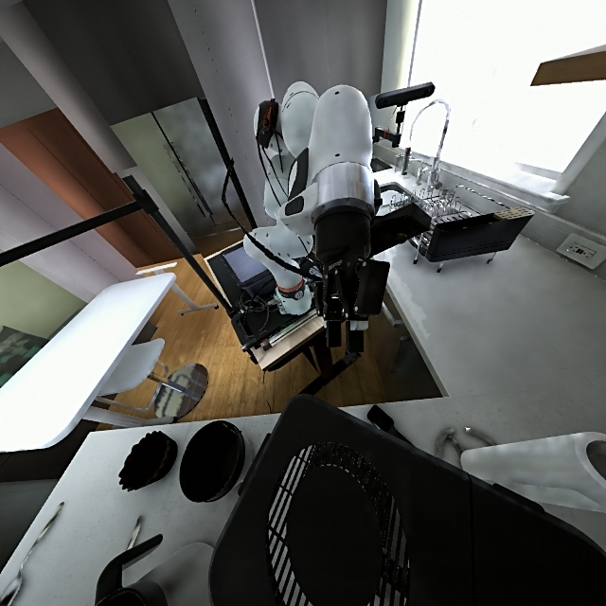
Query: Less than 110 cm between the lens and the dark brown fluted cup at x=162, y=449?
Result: yep
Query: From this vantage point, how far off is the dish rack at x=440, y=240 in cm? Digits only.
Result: 65.2
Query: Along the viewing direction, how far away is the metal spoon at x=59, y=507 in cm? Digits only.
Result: 48.3
